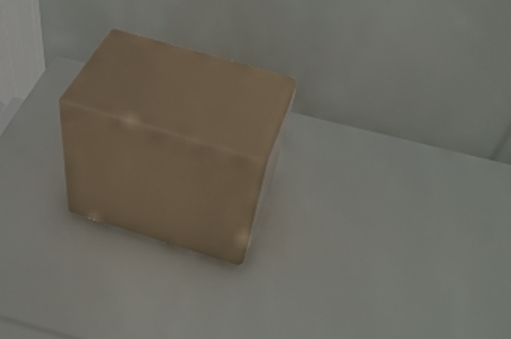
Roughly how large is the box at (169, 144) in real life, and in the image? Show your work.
Actual size ≈ 12.2 cm
Edges: (60, 114), (274, 173)
Size in the image = √((274 - 60)² + (173 - 114)²) = 222 px
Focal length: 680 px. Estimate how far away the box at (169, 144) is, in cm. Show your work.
Distance = focal length · actual size / size in the image = 680 · 12.2 / 222 = 37.4 cm
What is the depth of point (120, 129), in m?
0.361
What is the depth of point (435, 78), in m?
0.491
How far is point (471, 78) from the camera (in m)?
0.484
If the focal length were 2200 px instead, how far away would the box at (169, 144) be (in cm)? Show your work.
Distance = focal length · actual size / size in the image = 2200 · 12.2 / 222 = 120.9 cm
